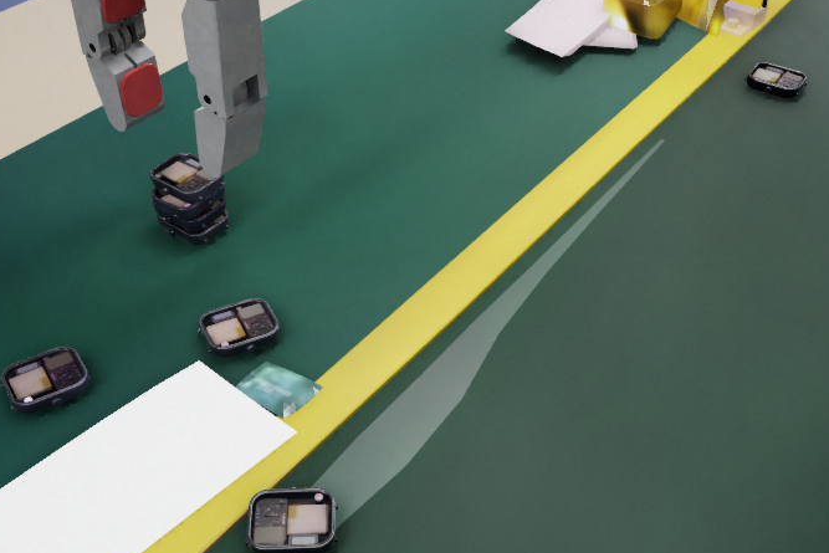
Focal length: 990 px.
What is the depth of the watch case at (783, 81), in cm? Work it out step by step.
Real size ≈ 4.7 cm
Edges: (749, 72), (802, 87)
Apparent size = √((802 − 749)² + (87 − 72)²) = 55 px
Distance from the camera = focal length × real size / apparent size = 990 × 4.7 / 55 = 84.6 cm
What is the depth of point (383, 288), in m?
0.647
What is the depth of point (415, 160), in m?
0.759
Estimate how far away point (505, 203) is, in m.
0.719
